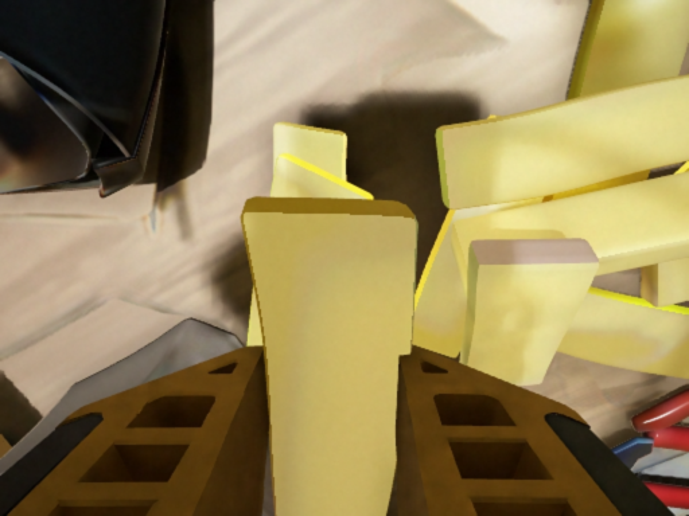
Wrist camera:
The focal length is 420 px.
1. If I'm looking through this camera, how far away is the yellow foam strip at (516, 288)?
0.111 meters.
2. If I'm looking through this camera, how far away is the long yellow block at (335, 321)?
0.081 meters.
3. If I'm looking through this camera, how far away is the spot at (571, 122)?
0.122 meters.
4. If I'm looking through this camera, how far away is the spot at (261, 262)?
0.076 meters.
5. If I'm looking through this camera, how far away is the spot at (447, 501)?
0.047 meters.
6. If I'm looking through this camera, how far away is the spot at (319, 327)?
0.081 meters.
